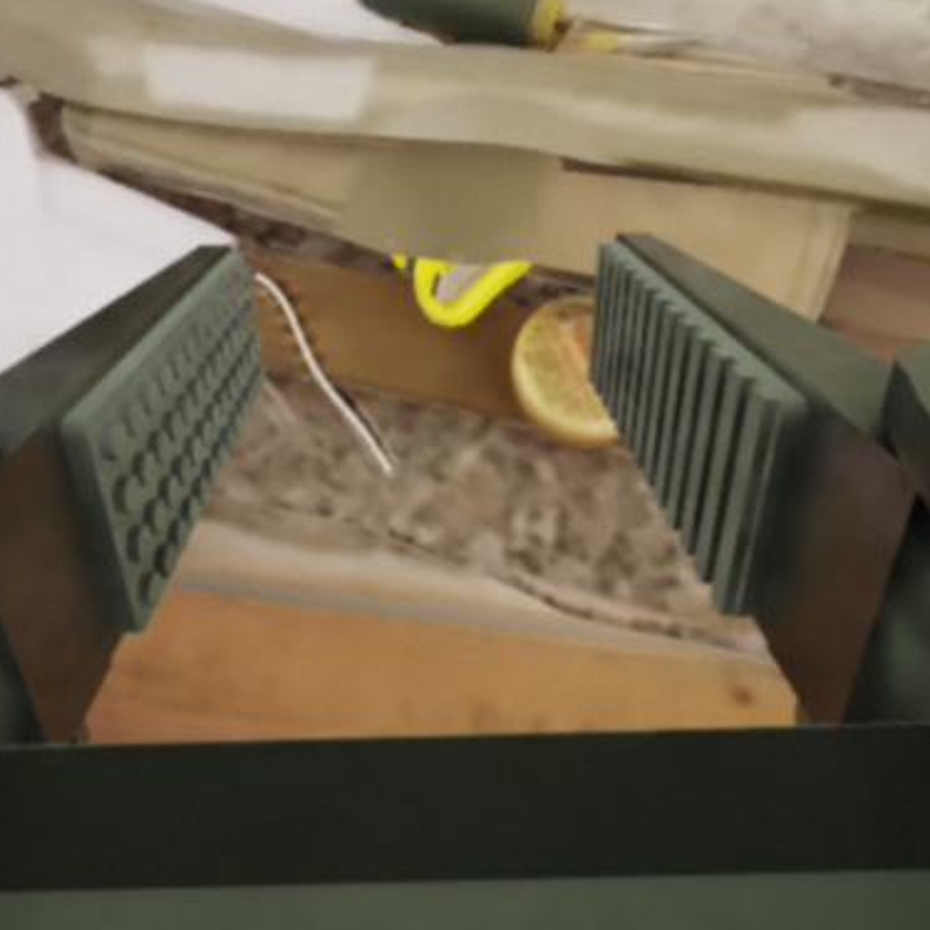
Does aligning the hand with pixel (x=489, y=199) involve moving right? Reply YES or NO.
YES.
how much further forward from the gripper tips to pixel (x=489, y=199)
In inches, please. Tell me briefly.
Around 2.7 inches to go.
does the gripper need to shift right to line up with pixel (x=678, y=43)
Reply YES or NO.
YES.
What two moves in the plane normal to the approach direction would put the TCP in line with pixel (x=110, y=678) (inches)? Tell me briefly.
Move 2.8 inches to the left and 3.6 inches down.
Along the approach direction, how far is pixel (x=678, y=43) past the fingertips (inches)? Tell me briefly.
Around 5.0 inches forward.
How much more forward travel do the fingers need to be level with pixel (x=110, y=678) (inches)? Tell me briefly.
Estimated 0.5 inches.
